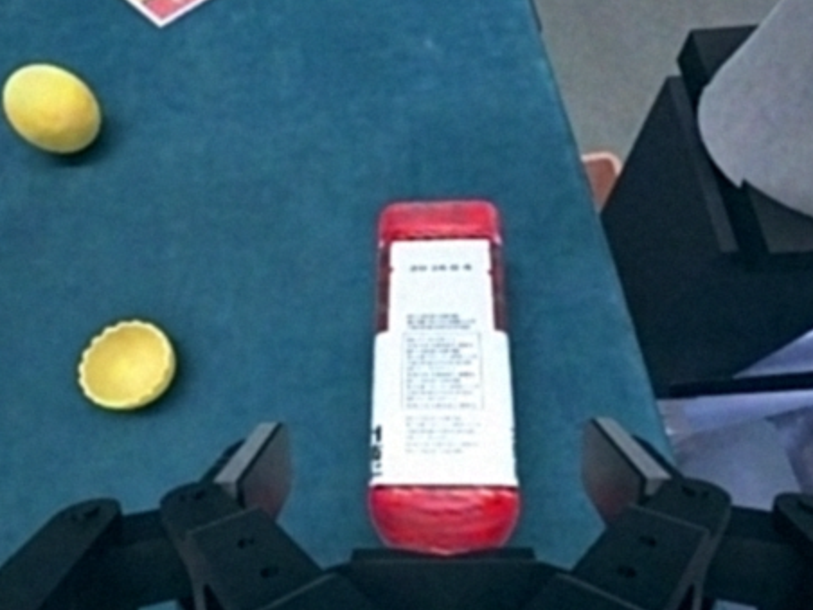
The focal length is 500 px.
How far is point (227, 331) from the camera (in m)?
0.286
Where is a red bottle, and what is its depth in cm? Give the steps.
Pixel: (446, 376)
Endpoints: (374, 378), (510, 378)
Size in the image = 510 - 374 = 136 px
True size ≈ 5.7 cm
Depth = focal length * true size / size in the image = 500 * 5.7 / 136 = 21.0 cm
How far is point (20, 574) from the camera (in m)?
0.080
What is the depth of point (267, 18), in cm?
38.4
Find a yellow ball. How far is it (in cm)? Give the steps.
Pixel: (53, 96)
Endpoints: (34, 143), (69, 73)
Size in the image = sqrt((69 - 34)^2 + (143 - 73)^2) = 78 px
True size ≈ 4.9 cm
Depth = focal length * true size / size in the image = 500 * 4.9 / 78 = 31.4 cm
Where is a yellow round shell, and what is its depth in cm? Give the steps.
Pixel: (137, 378)
Endpoints: (81, 364), (174, 364)
Size in the image = 174 - 81 = 93 px
True size ≈ 4.9 cm
Depth = focal length * true size / size in the image = 500 * 4.9 / 93 = 26.3 cm
